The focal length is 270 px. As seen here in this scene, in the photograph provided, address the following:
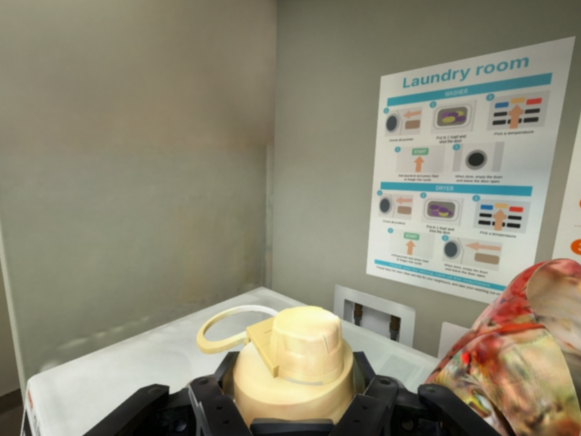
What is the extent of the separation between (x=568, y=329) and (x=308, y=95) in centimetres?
88.5

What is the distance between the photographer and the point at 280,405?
0.123 metres

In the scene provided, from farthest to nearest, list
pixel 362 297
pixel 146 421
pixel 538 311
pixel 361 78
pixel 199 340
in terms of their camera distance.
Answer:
pixel 362 297 > pixel 361 78 > pixel 538 311 > pixel 199 340 > pixel 146 421

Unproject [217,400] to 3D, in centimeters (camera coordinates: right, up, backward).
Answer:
(-2.7, -6.8, -10.2)

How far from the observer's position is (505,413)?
0.881 feet

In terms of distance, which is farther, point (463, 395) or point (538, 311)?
point (538, 311)

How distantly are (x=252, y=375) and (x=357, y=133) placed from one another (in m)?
0.816

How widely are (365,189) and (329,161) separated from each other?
6.39 inches

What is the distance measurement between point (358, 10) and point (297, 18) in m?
0.233

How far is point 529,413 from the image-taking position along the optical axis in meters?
0.260

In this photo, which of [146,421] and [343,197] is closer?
[146,421]

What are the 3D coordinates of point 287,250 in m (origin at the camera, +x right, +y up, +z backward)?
(-0.008, -0.131, -1.084)

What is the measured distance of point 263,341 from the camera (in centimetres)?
16.1

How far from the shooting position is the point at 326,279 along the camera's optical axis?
0.979m

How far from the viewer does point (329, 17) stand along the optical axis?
860 millimetres

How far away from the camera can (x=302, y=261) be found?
1040 millimetres

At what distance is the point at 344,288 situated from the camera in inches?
36.56
